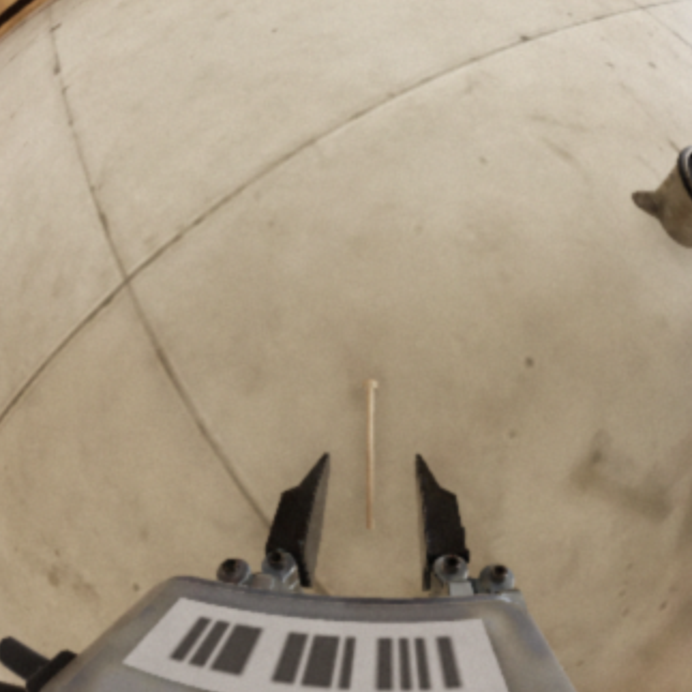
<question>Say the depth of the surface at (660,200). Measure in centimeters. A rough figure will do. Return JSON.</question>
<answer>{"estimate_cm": 17}</answer>
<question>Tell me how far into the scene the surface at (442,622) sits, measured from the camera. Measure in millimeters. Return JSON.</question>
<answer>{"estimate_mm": 28}</answer>
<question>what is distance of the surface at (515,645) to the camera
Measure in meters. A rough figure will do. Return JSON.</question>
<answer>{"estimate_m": 0.02}</answer>
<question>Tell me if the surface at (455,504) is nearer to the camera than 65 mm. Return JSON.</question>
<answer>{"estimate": false}</answer>
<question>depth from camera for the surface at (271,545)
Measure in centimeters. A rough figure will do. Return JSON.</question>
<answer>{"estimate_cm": 11}</answer>
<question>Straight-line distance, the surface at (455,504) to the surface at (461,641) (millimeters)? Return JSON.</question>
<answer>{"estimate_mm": 102}</answer>
